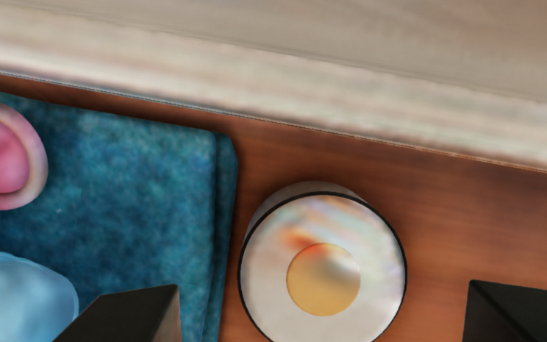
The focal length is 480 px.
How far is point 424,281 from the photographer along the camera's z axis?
115 millimetres

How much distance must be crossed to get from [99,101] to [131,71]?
4.3 centimetres

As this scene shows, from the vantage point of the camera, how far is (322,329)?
0.090 m

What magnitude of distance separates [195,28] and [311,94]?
2.0cm

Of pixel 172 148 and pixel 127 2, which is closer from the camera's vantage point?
pixel 127 2

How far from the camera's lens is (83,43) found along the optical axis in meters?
0.073

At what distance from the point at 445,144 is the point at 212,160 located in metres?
0.050

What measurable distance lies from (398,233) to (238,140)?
1.70 inches

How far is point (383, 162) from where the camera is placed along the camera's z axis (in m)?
0.112

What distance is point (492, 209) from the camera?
11.3 centimetres

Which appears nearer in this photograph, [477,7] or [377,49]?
[477,7]

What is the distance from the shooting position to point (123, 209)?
0.346 ft

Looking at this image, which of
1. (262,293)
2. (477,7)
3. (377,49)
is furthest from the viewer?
(262,293)

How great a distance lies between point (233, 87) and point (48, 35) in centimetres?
2.9

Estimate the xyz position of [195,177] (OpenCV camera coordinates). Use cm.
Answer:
(-1.7, 0.1, 10.5)

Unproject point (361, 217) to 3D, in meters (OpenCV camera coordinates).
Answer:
(0.016, 0.008, 0.088)

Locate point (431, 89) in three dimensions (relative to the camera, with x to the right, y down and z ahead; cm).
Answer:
(2.4, -1.2, 7.3)

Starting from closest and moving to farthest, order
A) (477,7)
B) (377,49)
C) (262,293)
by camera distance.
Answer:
(477,7)
(377,49)
(262,293)

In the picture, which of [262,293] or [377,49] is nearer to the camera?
[377,49]

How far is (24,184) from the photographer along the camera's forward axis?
0.095 m

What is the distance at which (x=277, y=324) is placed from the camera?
0.090m

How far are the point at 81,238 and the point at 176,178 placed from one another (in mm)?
25

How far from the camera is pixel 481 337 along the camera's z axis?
7.3 cm
